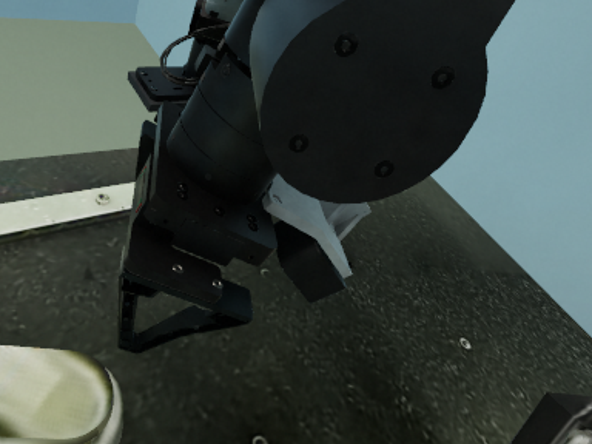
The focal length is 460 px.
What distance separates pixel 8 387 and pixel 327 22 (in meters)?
0.283

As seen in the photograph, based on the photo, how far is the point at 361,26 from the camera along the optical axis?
0.117 metres

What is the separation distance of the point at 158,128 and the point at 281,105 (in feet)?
0.450

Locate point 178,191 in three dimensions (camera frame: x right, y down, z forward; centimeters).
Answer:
(-5.4, -1.3, 19.8)

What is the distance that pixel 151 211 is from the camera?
0.191 metres

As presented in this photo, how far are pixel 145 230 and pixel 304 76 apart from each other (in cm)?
11.2

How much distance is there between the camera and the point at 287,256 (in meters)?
0.255

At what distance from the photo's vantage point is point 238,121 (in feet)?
0.657

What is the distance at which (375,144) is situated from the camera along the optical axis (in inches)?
5.33

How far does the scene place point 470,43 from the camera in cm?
12.4

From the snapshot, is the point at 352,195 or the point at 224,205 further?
the point at 224,205

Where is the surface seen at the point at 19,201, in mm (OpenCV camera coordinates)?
(-277, -22, 410)

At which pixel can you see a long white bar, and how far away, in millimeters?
(39,213), 411 millimeters

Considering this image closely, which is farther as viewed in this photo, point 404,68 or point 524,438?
point 524,438

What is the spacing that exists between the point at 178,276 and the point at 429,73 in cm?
12.0

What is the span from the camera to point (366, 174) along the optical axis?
0.141 metres

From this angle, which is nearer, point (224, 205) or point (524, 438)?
point (224, 205)

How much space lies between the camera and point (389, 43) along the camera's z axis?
120mm
